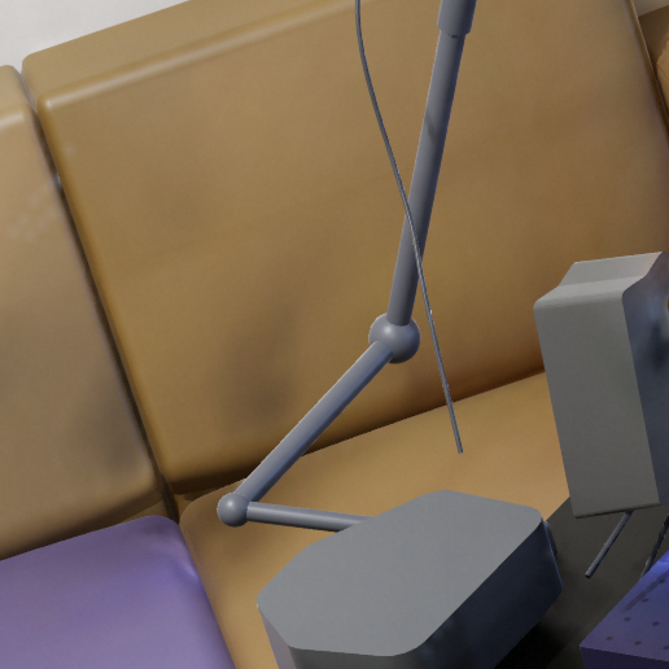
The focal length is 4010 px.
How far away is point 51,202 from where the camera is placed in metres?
3.910

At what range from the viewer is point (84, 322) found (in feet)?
12.922

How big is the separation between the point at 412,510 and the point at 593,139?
974 mm

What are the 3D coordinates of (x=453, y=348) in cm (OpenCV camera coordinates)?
(11.8, 1.3, 398.0)

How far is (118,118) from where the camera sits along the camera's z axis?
390.1cm

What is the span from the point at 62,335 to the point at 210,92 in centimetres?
27.9

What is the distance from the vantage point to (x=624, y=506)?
2988 millimetres

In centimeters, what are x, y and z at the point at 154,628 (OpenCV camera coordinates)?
(-16.7, 27.3, 372.7)

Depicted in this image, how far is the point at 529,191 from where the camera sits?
3.965m

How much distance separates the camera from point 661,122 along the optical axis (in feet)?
13.089

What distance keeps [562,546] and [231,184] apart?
88.2 cm

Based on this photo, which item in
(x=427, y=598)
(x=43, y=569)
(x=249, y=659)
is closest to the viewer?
(x=427, y=598)

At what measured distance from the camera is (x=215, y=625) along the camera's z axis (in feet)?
12.310

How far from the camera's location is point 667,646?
2.939 m

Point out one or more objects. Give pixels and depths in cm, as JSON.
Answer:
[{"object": "grey faceted block", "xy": [409, 626], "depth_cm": 292.7}]

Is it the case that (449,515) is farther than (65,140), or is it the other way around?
(65,140)

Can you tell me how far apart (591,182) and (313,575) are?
1039 mm

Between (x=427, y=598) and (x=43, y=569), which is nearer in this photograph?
(x=427, y=598)
